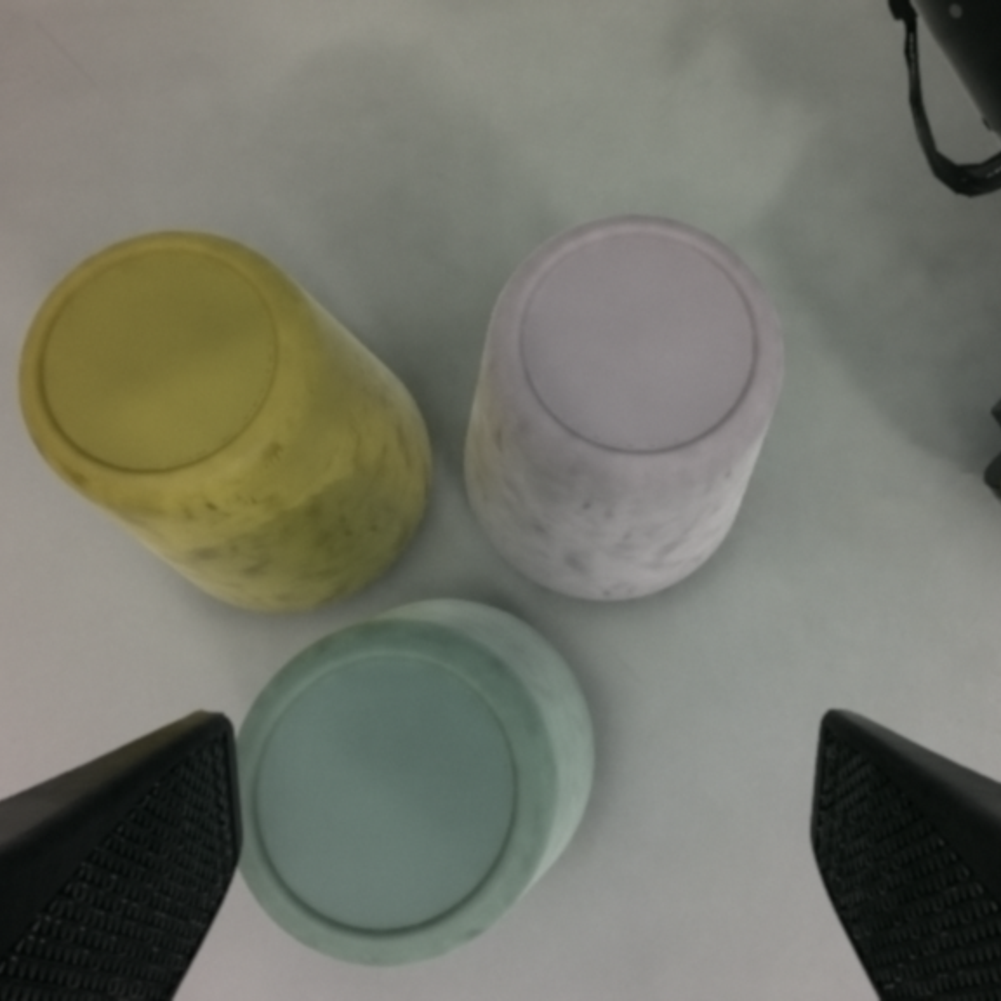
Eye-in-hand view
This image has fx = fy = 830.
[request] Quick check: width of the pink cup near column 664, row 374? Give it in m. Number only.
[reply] 0.056
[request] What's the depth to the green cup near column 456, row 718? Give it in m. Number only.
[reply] 0.141
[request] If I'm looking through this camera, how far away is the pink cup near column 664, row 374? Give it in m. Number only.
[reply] 0.152
